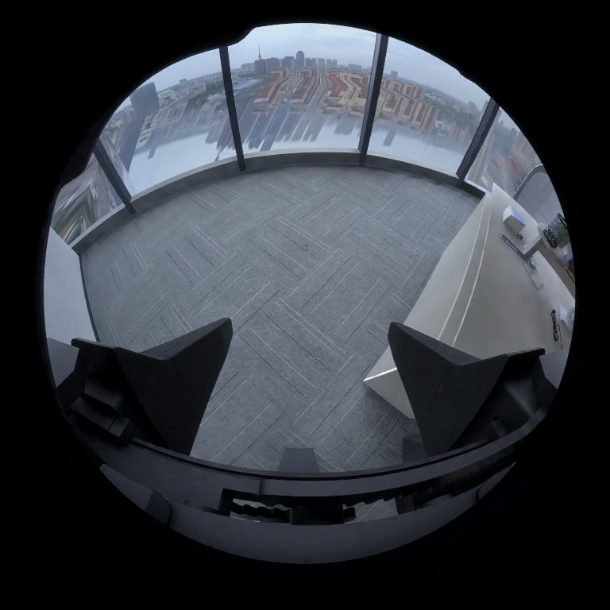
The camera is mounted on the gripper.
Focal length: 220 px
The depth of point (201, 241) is 1439 mm.
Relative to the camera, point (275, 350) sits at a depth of 1116 mm.
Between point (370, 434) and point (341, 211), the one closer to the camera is point (370, 434).
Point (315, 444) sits 912 mm from the camera.
